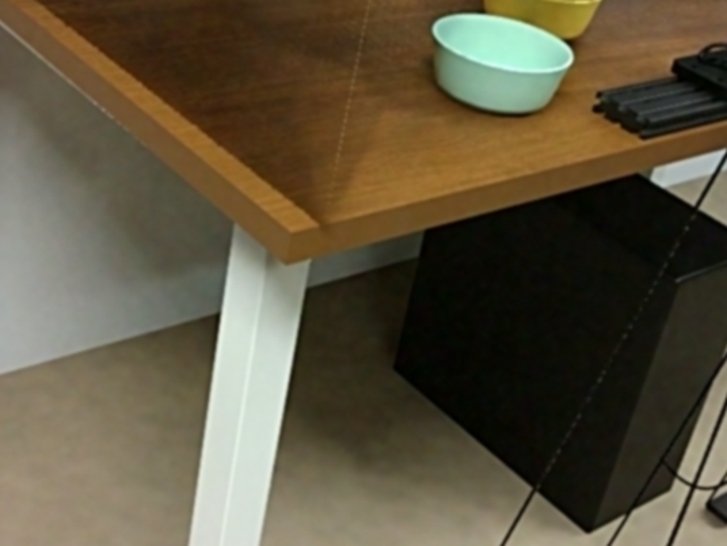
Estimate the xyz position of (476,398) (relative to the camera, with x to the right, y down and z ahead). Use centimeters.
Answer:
(16.5, 18.3, 185.3)

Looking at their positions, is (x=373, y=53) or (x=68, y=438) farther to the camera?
(x=68, y=438)

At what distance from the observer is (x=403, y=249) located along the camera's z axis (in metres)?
2.269

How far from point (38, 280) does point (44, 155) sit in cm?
19.9

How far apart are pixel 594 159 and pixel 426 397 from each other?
979 millimetres

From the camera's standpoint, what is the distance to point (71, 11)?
3.526 feet

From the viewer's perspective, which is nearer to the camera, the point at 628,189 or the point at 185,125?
the point at 185,125

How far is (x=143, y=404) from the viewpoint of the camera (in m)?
1.815

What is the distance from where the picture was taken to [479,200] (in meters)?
0.937

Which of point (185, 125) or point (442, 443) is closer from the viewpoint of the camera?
point (185, 125)

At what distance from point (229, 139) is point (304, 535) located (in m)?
0.848

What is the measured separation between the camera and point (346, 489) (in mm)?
1738

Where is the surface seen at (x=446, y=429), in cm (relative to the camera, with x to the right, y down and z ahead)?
(12.4, 23.3, 188.9)

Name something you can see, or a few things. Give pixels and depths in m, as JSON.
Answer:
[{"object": "mint green small bowl", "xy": [488, 49], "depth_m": 1.112}]

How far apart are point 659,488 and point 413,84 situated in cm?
96.6

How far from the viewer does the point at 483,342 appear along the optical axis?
1.815 metres

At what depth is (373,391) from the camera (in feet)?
6.354

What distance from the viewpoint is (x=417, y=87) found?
3.493 feet
